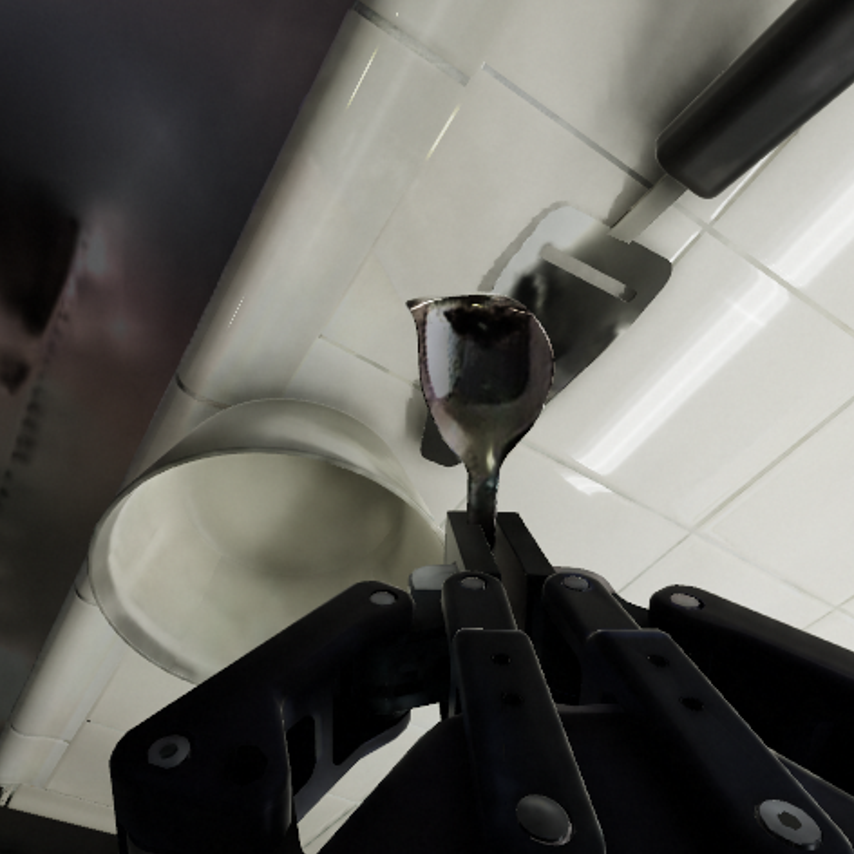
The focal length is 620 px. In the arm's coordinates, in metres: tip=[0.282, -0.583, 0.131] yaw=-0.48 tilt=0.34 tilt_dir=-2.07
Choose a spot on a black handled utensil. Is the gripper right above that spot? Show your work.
Black handled utensil: at (764, 87)
Spot straight below the gripper: (438, 353)
Gap right in the image ≈ 0.081 m
Gap up in the image ≈ 0.101 m
Image right, in the arm's axes = (cos(yaw), sin(yaw)) = (cos(-0.48), sin(-0.48)) = (0.887, -0.462)
Image up, in the arm's axes = (-sin(yaw), cos(yaw)) = (0.462, 0.887)
Move = gap right · image right + gap up · image up = 0.081 · (0.887, -0.462) + 0.101 · (0.462, 0.887) = (0.119, 0.052) m
Goal = tip + move = (0.282, -0.583) + (0.119, 0.052) = (0.401, -0.531) m
Distance to move = √(0.119² + 0.052²) = 0.130 m
Lined up (within 0.02 m)? 0.130 ≥ 0.02, so no
